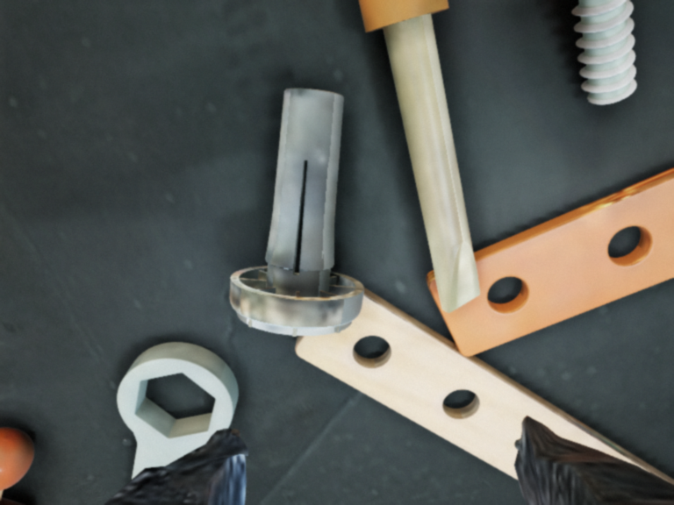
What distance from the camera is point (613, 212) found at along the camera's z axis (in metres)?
0.136

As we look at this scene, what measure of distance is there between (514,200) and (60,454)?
0.181 meters

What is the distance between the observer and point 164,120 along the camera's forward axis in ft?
0.438

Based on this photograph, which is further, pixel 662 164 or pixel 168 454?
pixel 168 454

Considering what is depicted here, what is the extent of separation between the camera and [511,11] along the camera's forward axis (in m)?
0.123

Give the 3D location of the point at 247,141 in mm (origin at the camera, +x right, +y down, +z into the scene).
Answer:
(-25, -31, 135)

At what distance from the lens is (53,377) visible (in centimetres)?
16.7

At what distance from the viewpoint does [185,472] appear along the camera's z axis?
0.066 meters

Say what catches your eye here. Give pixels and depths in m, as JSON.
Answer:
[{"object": "orange handled screwdriver", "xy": [460, 263], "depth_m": 0.132}, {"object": "orange flat strip", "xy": [573, 257], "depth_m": 0.141}, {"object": "grey wrench", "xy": [212, 373], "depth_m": 0.153}, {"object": "plastic screw", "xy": [606, 19], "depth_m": 0.109}]

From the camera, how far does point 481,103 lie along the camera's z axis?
13.1 cm

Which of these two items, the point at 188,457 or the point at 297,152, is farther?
the point at 297,152

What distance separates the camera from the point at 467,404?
0.557 feet

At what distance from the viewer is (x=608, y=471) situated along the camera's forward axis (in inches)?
2.47

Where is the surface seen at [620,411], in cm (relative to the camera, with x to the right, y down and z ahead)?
(9.8, 5.5, 17.0)

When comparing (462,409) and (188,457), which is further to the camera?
(462,409)

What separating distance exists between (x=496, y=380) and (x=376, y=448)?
0.168ft

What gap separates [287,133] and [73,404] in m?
0.126

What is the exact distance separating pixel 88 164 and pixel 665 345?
0.187 metres
